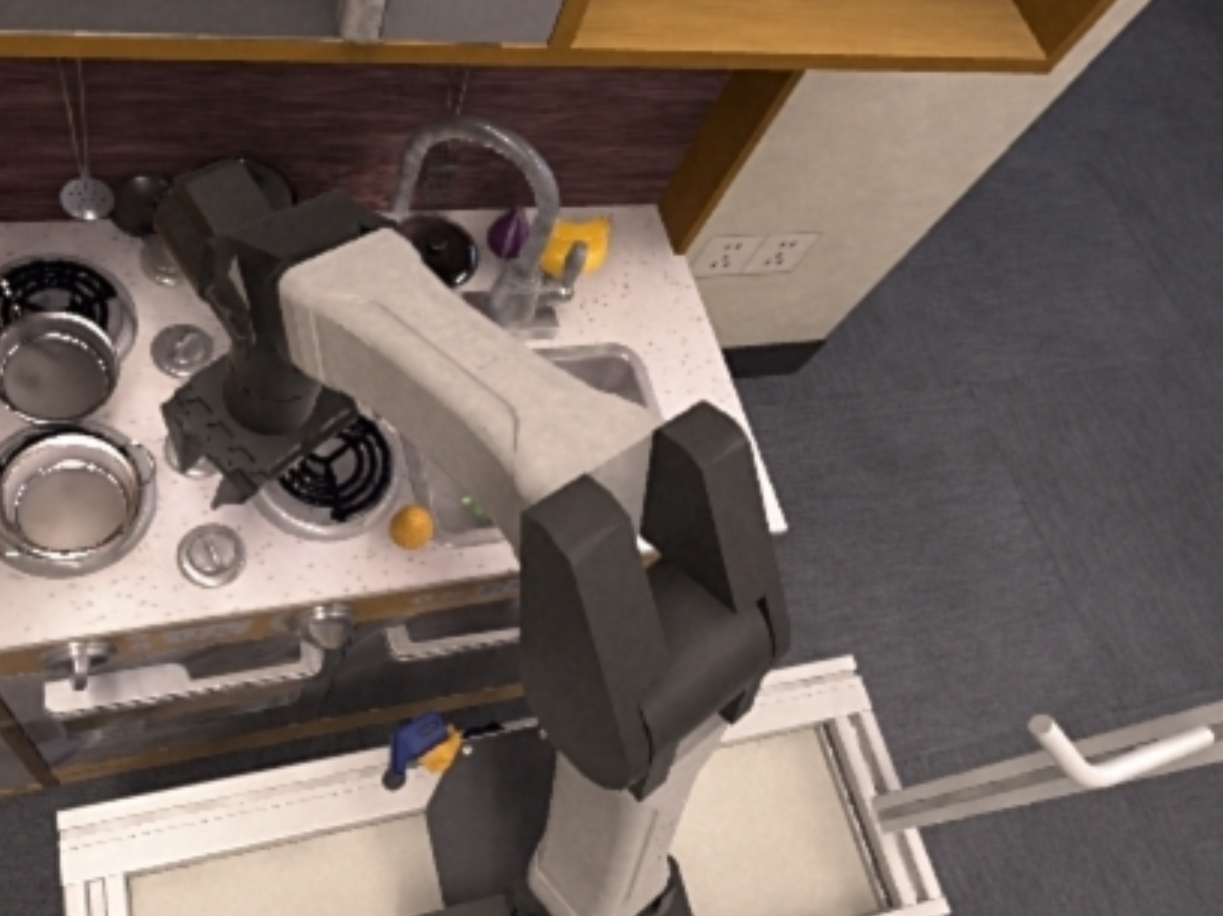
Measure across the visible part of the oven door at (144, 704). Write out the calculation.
Actual span ≈ 29.2 cm
Edge pixels: (21, 724), (333, 675)
Apparent span = √((333 − 21)² + (724 − 675)²) = 316 px
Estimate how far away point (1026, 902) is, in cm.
144.2
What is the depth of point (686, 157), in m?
1.000
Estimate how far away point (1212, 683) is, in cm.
169.1
